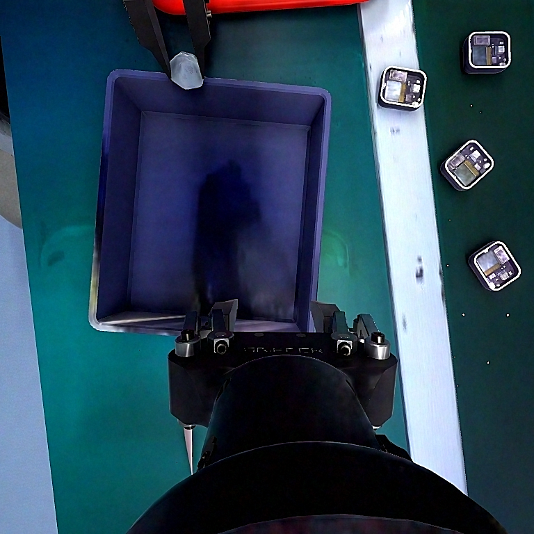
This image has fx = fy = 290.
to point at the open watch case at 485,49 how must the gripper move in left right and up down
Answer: Right: 8.7 inches; up: 9.5 inches
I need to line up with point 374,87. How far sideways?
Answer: Right: 4.3 inches
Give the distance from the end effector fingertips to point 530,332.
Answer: 11.6 inches
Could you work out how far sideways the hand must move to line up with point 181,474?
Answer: Left: 3.7 inches
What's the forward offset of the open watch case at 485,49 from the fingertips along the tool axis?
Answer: 4.1 inches
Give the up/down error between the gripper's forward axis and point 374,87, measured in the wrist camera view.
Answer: Up: 8.0 inches
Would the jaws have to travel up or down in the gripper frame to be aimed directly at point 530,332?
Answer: Down
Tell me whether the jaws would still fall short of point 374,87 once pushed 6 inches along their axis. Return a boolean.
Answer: False
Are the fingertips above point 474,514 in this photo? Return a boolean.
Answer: True
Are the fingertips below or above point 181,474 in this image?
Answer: Above
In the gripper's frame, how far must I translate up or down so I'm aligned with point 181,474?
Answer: Down: 7.9 inches
